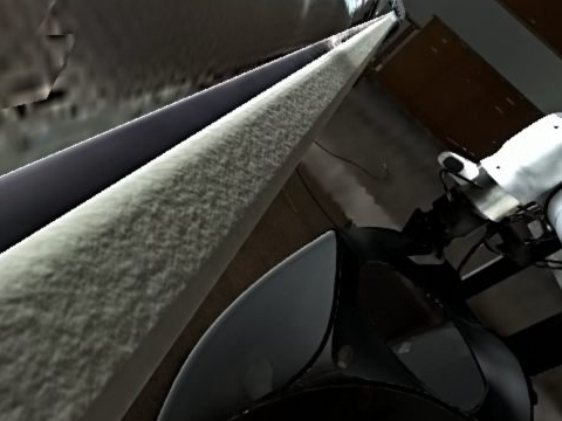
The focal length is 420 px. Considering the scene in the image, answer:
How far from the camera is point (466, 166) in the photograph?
696 mm

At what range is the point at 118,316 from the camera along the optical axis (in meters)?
0.05

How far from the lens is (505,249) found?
0.72 meters

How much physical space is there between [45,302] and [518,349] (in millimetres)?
1228

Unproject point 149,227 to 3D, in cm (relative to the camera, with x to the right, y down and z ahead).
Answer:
(-2.1, 0.2, 6.4)

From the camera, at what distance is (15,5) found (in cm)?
8.7

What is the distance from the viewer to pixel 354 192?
2.33 m

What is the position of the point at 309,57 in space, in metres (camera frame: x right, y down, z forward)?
(0.013, -0.082, 0.213)

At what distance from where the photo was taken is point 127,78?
0.13m

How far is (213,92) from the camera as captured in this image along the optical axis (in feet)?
0.37

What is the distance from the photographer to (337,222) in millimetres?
1973

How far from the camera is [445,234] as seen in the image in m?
0.72

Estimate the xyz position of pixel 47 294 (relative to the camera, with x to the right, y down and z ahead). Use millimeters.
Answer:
(-28, 9, 47)
